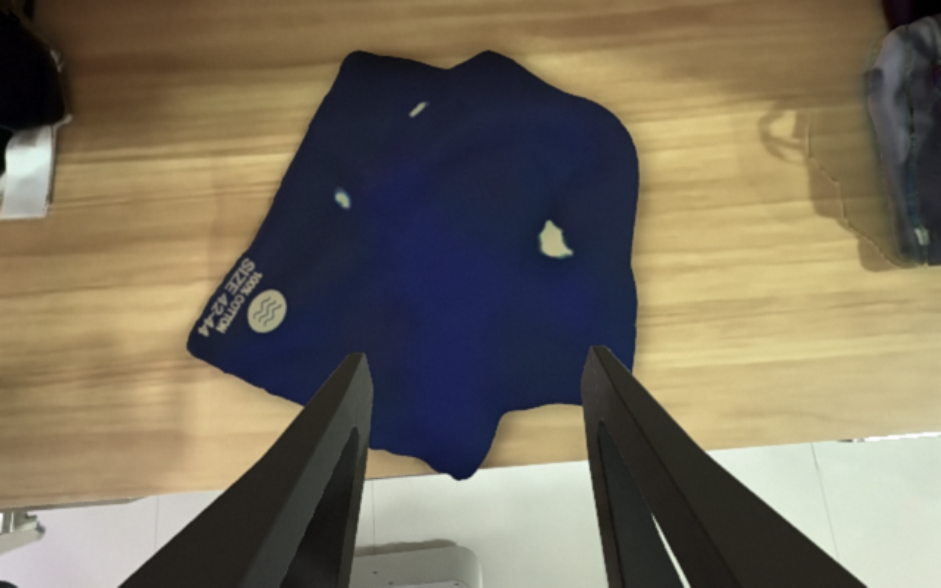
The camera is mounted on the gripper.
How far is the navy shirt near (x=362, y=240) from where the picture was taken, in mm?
318mm.
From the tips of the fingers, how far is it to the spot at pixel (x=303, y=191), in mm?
270mm.
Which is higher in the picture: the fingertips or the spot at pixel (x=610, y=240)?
The spot at pixel (x=610, y=240).
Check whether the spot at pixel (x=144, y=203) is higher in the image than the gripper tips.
Yes.
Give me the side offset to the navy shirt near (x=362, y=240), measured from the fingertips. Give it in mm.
77mm to the left.
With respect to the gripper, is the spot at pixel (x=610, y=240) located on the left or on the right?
Right.
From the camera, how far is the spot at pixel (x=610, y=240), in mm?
313mm.
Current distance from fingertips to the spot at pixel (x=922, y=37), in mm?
413mm.
